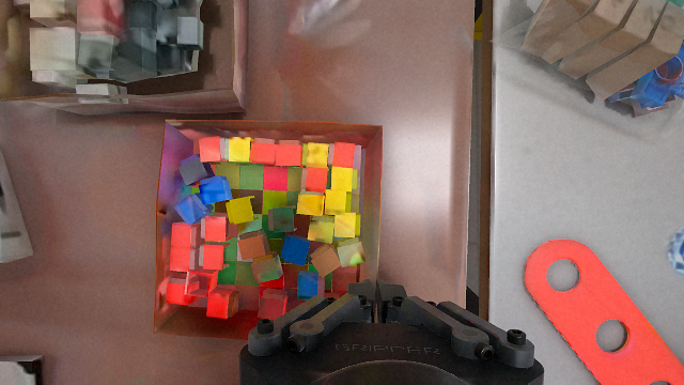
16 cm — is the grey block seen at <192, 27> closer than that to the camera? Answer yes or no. no
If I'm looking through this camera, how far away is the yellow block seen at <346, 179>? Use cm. 22.7 cm from the camera.
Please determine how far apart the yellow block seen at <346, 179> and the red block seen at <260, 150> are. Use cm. Best guess: 5.6 cm.
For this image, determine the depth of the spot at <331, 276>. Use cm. 24.0 cm or so.
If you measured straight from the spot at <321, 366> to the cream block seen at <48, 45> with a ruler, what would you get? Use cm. Best guess: 22.0 cm.
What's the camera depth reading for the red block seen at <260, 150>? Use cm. Depth: 22.9 cm.
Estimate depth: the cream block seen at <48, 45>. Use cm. 20.2 cm.
